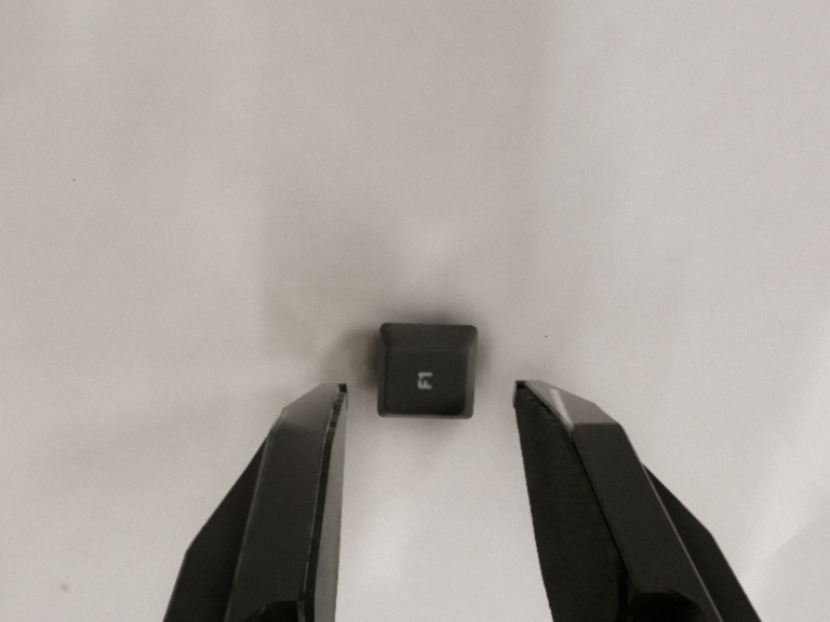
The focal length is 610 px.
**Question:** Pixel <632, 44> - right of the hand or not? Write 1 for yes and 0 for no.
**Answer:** 1

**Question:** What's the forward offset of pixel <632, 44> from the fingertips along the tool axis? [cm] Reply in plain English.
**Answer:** Pixel <632, 44>: 2.7 cm.

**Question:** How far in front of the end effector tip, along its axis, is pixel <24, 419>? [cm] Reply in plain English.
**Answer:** About 0.6 cm along the axis.

